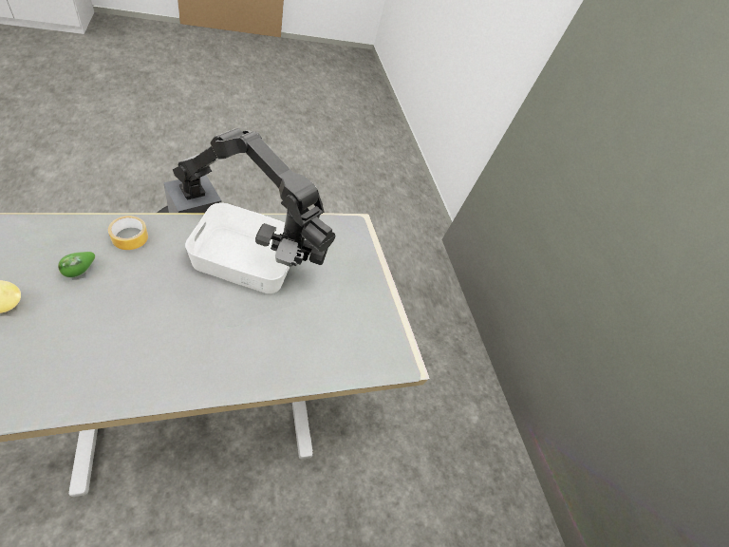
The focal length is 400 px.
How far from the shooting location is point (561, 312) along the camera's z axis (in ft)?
5.437

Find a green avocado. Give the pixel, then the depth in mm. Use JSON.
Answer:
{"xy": [79, 267], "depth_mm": 954}

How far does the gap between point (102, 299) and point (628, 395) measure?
1626 millimetres

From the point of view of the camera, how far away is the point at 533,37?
1.938m

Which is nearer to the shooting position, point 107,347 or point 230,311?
point 107,347

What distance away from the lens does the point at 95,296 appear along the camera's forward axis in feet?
3.163

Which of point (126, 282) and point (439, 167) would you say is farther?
point (439, 167)

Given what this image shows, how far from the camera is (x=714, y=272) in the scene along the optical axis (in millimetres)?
1156

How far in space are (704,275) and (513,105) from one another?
1.259 metres

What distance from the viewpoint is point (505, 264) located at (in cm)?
198.2

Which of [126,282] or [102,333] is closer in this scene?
[102,333]

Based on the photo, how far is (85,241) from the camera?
105.1 cm

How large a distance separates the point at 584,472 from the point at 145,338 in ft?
5.242

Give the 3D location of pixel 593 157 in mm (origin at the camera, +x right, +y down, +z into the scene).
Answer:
(822, -422, 1512)

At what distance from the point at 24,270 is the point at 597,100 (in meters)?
1.883

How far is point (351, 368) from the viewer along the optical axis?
1.027 meters

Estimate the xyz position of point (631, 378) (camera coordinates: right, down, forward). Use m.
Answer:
(0.870, 0.345, 1.380)

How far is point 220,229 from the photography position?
1192 mm
